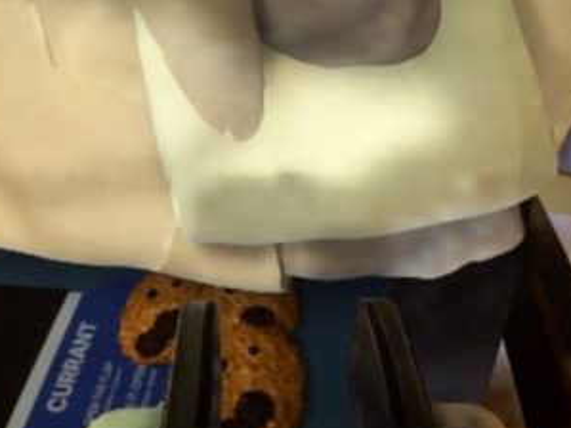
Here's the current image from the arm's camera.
Operator: What's the z-distance of the surface at (388, 176) from the camera? Use centimetres. Tell me briefly.
Robot: I'd estimate 18 cm.
Operator: What depth does the camera see the napkin at pixel (482, 134) at? Use centimetres. Tell me briefly.
Robot: I'd estimate 17 cm.
Operator: From this vantage point, how far off is the surface at (539, 188)? Use centimetres. Tell me briefly.
Robot: That's 18 cm.
Operator: Please estimate how far the surface at (207, 241) lies from the napkin at pixel (482, 134). Use centimetres. Tell me briefly.
Robot: Roughly 10 cm in a straight line.
